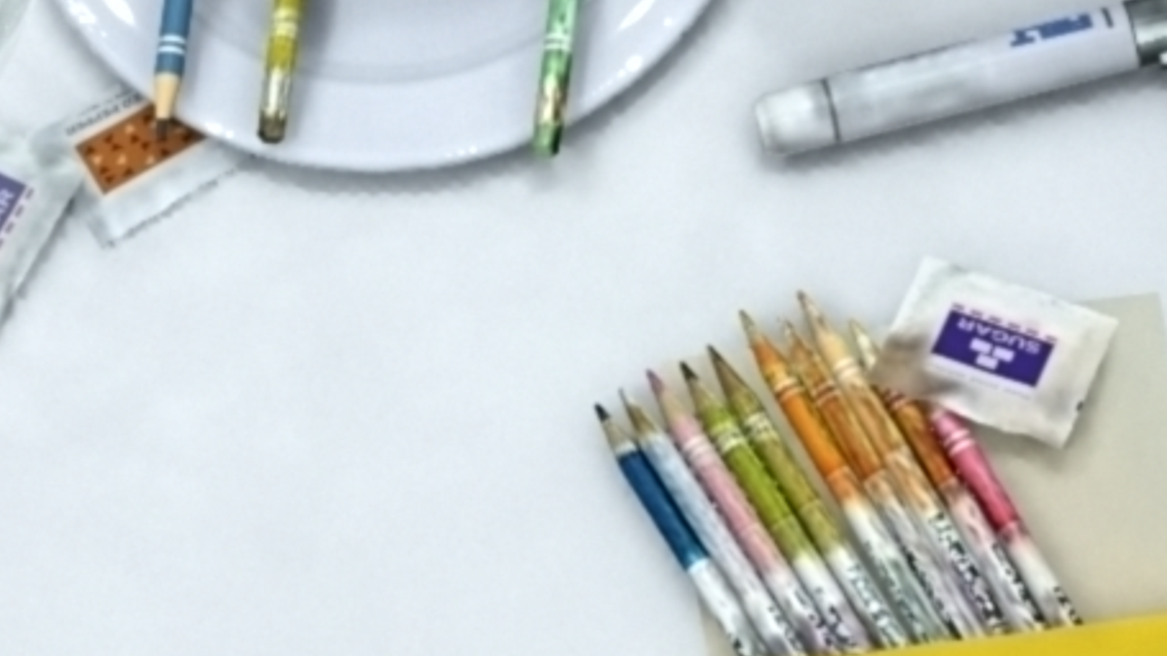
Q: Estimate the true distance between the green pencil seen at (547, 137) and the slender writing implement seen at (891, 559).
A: 0.4 feet
